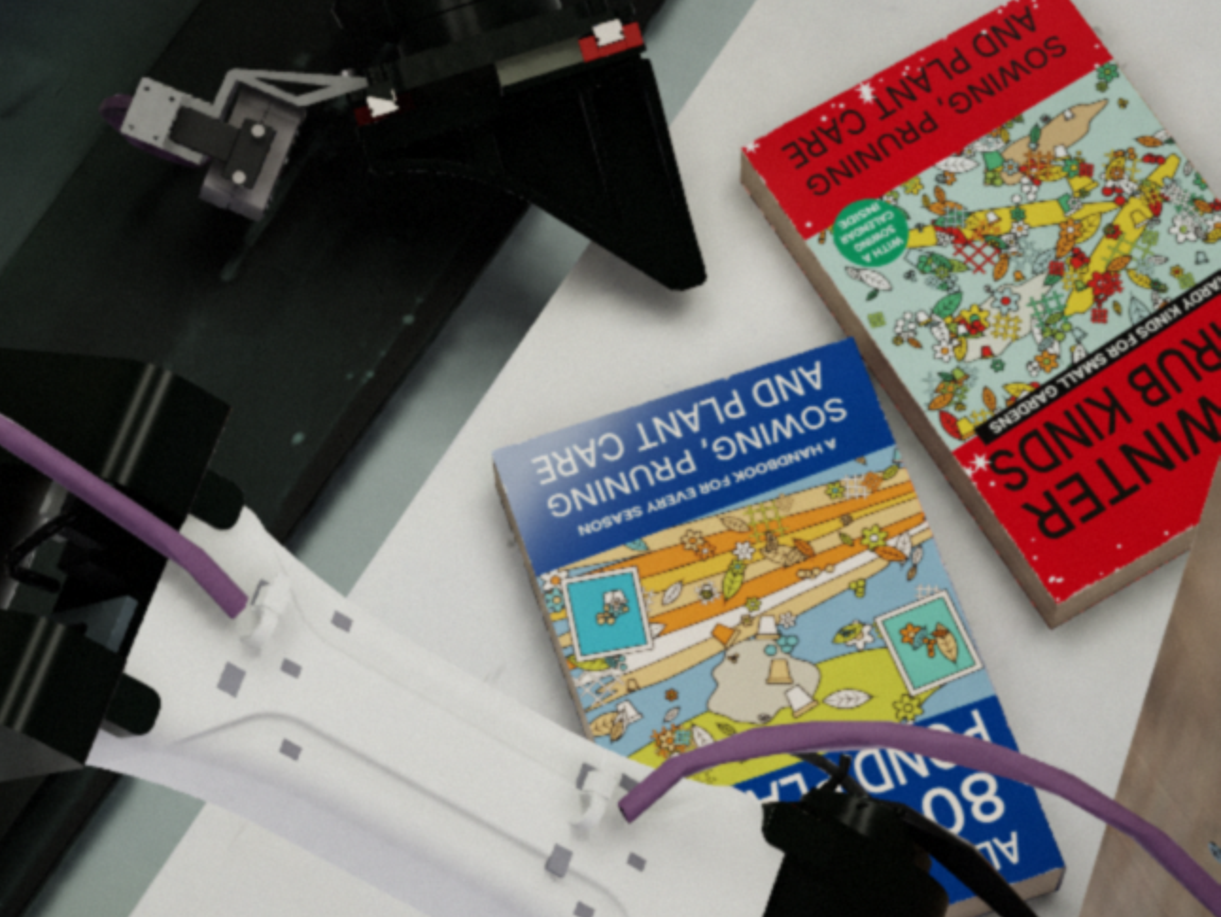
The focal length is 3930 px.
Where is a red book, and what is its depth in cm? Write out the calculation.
Position in the image: (1097, 337)
Opposite edges: (892, 399), (1205, 182)
Span in pixels = √((1205 - 892)² + (399 - 182)²) = 381 px
Actual span ≈ 13.4 cm
Distance from the camera = focal length × actual span / span in pixels = 3930 × 13.4 / 381 = 138.2 cm
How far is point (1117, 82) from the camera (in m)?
1.365
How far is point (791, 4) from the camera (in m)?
1.406
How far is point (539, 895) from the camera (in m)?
0.920
